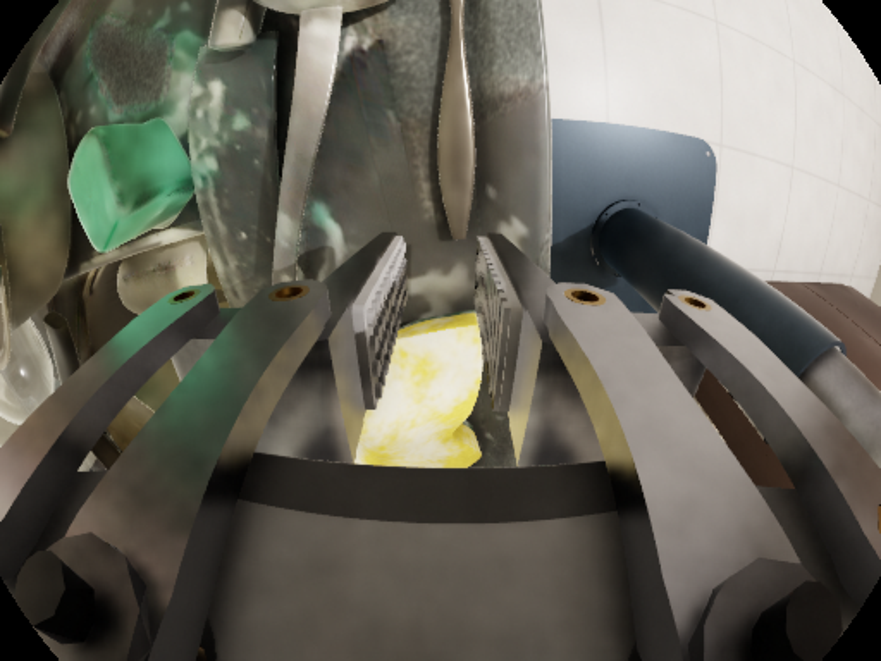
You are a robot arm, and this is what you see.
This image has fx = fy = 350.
How far must the jaws travel forward to reach the level of the teaspoon?
[A] 13 millimeters [B] 27 millimeters
Answer: B
How far must the jaws travel forward to reach the level of the steel ladle?
Answer: 10 millimeters
How far must the jaws travel forward to reach the level of pixel (x=234, y=73)?
[A] 11 millimeters [B] 24 millimeters [C] 116 millimeters [D] 53 millimeters
Answer: B
How far must the jaws travel forward to reach the level of pixel (x=326, y=207)?
[A] 62 millimeters [B] 113 millimeters [C] 34 millimeters
Answer: C
How far must the jaws travel forward to reach the level of pixel (x=265, y=183)?
Answer: 29 millimeters
Operator here: in the gripper camera, should I jog up or down to aim at the teaspoon?
[A] down [B] up
Answer: B
Tell me how to nudge the arm so it's aiming right at the steel ladle.
[A] left by 39 millimeters, up by 73 millimeters [B] right by 39 millimeters, up by 73 millimeters [C] left by 39 millimeters, down by 73 millimeters [D] right by 39 millimeters, down by 73 millimeters
Answer: A
Check: pixel (x=326, y=207) lies to the left of the end effector?
[A] No [B] Yes
Answer: B
